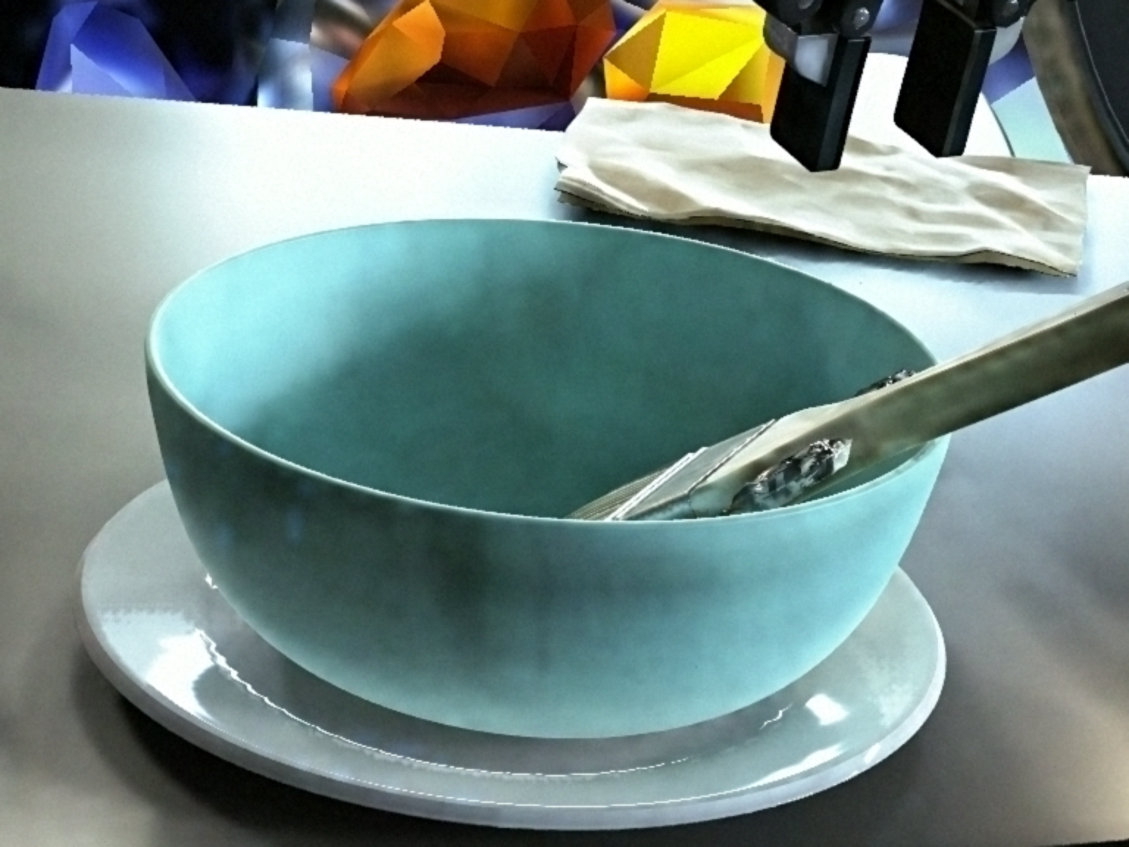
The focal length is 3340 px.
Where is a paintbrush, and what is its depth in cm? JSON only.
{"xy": [1094, 341], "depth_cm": 64.4}
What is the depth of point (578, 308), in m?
0.786
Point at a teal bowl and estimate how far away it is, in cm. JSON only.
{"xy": [365, 474], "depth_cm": 77.1}
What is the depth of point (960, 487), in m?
0.840
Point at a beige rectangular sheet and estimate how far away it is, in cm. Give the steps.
Position in the image: (663, 183)
Opposite edges: (558, 146), (1086, 225)
Apparent span = sqrt((1086 - 558)**2 + (225 - 146)**2) = 534 px
Actual span ~ 16.5 cm
Distance from the camera = focal length * actual span / apparent span = 3340 * 16.5 / 534 = 103.2 cm
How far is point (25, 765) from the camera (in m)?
0.669
